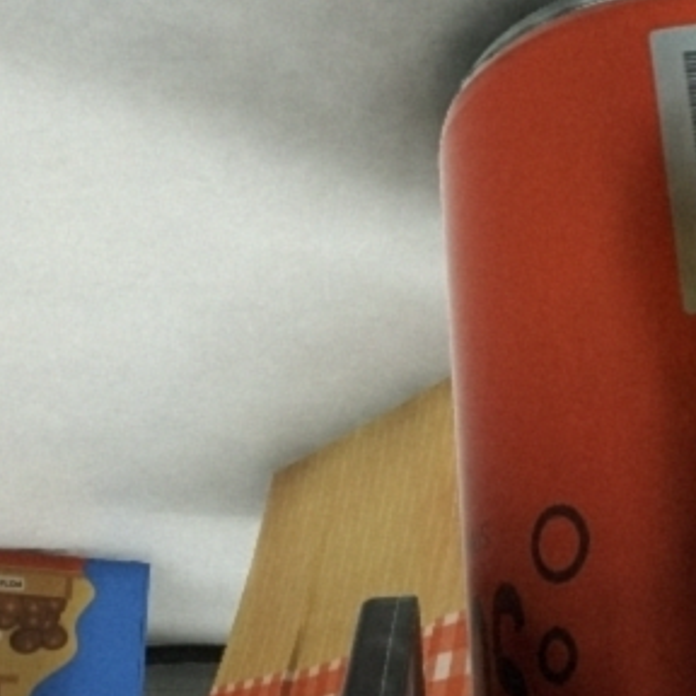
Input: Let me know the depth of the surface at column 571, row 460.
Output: Close to 141 millimetres.
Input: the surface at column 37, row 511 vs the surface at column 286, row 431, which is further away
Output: The surface at column 37, row 511 is the more distant one.
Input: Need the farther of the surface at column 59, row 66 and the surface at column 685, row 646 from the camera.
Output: The surface at column 59, row 66 lies farther out.
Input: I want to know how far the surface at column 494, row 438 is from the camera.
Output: I'd say 152 millimetres.
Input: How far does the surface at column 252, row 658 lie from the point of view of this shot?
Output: Roughly 344 millimetres.
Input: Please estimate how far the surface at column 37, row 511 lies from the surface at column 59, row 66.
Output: Somewhere around 256 millimetres.
